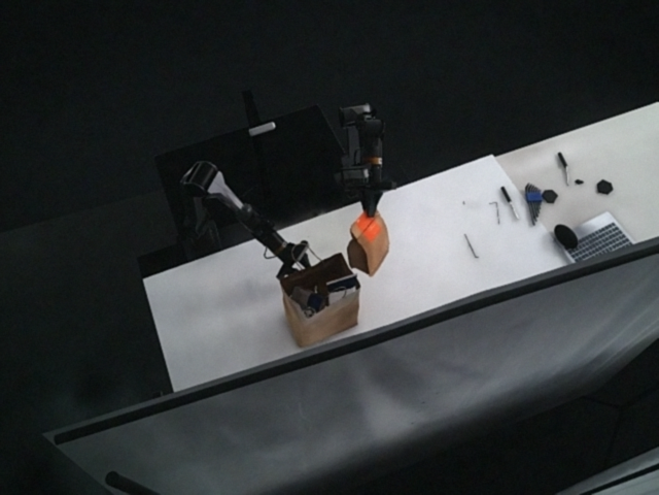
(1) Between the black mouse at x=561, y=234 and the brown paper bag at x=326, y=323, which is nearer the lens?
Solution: The brown paper bag.
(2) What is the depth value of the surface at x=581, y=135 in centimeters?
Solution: Approximately 226 cm.
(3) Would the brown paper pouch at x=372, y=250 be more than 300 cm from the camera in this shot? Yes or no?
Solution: No.
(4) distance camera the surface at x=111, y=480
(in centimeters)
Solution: Approximately 84 cm.
